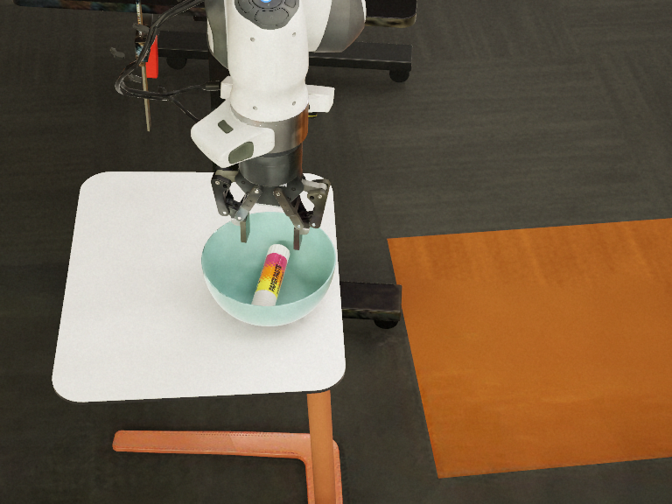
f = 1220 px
Operator: How far does pixel (555, 361) lie from the point of view of this shot in m? Format: JSON
Robot: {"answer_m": 2.34}
Operator: how far is it the multicoloured glue stick at (273, 275) to pixel (31, 159)
In m, please. Format: JSON
Robot: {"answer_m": 1.34}
Operator: If I'm looking through this camera, how far away is the multicoloured glue stick at (273, 275) in m? Format: JSON
Robot: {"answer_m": 1.56}
